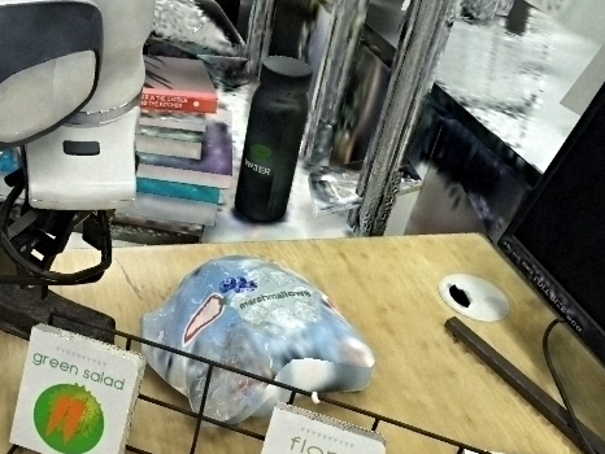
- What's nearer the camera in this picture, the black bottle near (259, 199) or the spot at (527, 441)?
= spot at (527, 441)
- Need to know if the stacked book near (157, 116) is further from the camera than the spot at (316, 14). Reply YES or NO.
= NO
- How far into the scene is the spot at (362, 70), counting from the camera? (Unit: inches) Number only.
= 63.8
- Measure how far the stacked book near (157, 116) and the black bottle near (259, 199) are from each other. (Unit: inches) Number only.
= 7.0
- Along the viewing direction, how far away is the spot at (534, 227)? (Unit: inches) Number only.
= 31.2
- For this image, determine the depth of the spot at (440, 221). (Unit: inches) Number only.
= 58.3
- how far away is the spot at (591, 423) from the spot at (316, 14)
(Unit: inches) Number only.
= 55.6
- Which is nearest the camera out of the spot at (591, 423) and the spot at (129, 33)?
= spot at (129, 33)
